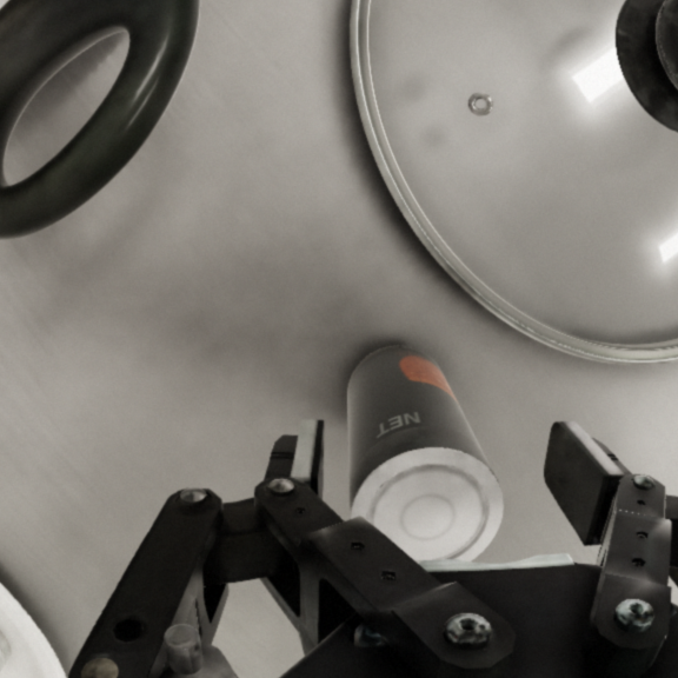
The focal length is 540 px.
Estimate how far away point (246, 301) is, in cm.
21.2
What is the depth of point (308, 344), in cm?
21.6
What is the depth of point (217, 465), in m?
0.233
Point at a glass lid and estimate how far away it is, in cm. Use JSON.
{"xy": [497, 80], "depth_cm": 16.2}
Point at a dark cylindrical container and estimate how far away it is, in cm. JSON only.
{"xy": [383, 380], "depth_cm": 18.0}
